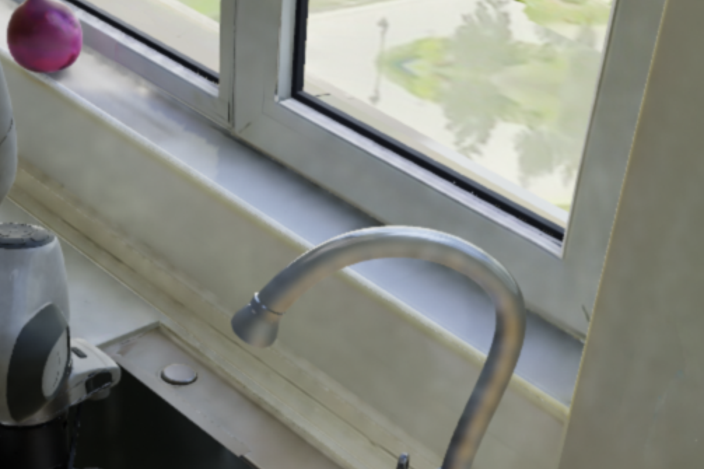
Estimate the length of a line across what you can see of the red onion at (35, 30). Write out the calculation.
Real span ≈ 8.9 cm
Edge pixels: (12, 56), (63, 2)
Span in the image = sqrt((63 - 12)^2 + (56 - 2)^2) = 74 px
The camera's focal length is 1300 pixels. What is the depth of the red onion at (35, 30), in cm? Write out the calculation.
Depth = focal length * real span / span in the image = 1300 * 8.9 / 74 = 156.4 cm
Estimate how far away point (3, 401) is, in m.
1.047
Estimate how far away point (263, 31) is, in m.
1.409
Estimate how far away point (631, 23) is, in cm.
107.8
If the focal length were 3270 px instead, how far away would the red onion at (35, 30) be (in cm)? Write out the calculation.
Depth = focal length * real span / span in the image = 3270 * 8.9 / 74 = 393.3 cm
